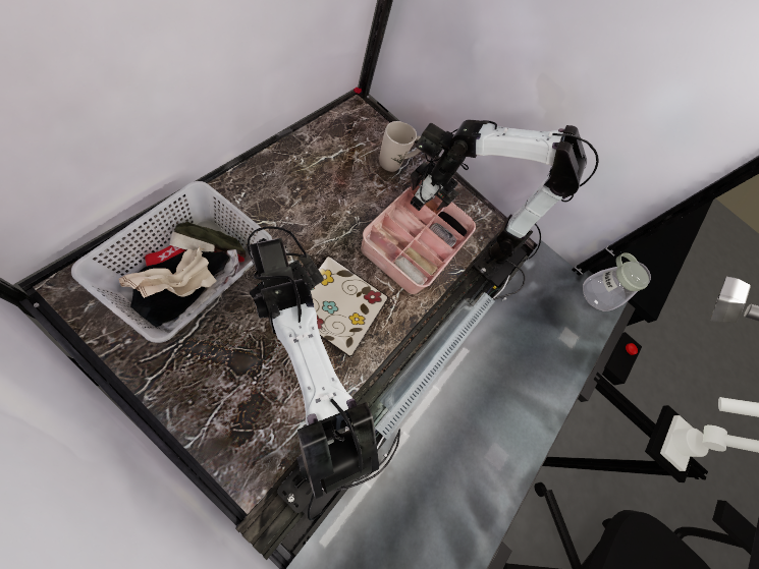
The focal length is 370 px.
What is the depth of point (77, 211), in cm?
84.7
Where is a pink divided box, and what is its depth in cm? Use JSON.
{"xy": [390, 235], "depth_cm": 113.7}
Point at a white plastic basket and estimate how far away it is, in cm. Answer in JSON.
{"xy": [199, 211], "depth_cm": 97.9}
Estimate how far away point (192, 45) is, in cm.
76.8
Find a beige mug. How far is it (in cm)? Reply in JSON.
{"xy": [396, 133], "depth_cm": 118.1}
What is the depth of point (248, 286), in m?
0.969
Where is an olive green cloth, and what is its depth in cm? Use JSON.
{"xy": [211, 238], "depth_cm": 93.8}
